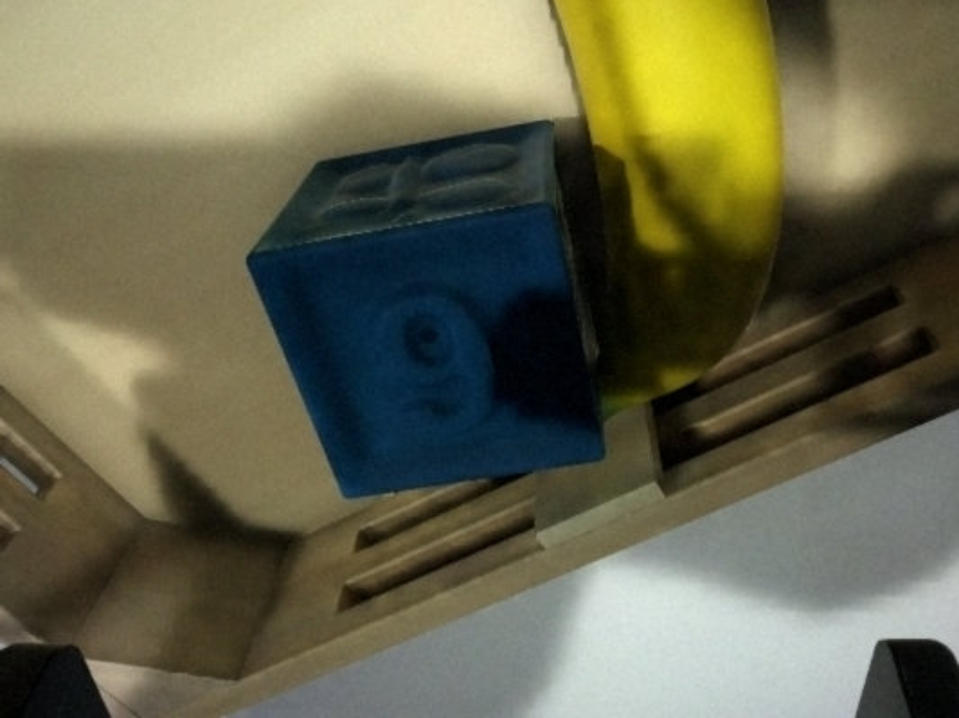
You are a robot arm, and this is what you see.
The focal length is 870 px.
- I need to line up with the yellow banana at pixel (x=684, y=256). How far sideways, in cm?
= right: 3.1
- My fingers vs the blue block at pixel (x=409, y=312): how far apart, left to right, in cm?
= left: 2.0
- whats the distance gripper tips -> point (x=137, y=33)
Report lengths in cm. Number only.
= 14.4
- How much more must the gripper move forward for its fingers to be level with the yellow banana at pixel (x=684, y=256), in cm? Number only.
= 7.5
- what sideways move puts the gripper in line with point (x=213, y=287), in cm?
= left: 7.7
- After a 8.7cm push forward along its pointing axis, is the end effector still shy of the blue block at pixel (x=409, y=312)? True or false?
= false
